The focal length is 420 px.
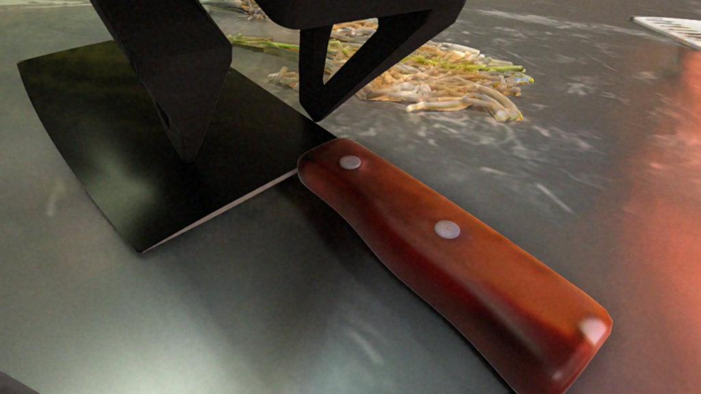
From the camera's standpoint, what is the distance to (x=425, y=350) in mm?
108

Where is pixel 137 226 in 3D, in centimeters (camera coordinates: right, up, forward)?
(-6.7, -0.9, 13.1)

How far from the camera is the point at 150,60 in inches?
3.21

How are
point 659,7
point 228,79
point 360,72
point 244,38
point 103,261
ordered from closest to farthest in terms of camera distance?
point 103,261 → point 360,72 → point 228,79 → point 244,38 → point 659,7

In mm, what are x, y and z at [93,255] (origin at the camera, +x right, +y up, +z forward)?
(-76, -17, 124)

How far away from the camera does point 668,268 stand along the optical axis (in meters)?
0.14

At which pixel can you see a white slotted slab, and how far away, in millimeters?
(667, 25), 429 millimeters

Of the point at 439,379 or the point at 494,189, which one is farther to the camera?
the point at 494,189

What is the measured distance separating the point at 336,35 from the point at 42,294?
251 millimetres

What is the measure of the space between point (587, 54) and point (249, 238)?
1.066 feet

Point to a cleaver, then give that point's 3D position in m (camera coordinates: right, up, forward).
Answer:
(508, 290), at (0.039, -0.023, 0.104)

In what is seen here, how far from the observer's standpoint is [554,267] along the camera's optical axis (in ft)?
0.45

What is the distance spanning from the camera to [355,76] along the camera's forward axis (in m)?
0.16

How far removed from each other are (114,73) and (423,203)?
0.584 feet

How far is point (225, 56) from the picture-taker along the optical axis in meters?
0.09

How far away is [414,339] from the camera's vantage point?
11.0cm

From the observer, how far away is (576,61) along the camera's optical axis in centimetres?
31.7

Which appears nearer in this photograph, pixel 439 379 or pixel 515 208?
pixel 439 379

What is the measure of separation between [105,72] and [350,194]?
16.1 centimetres
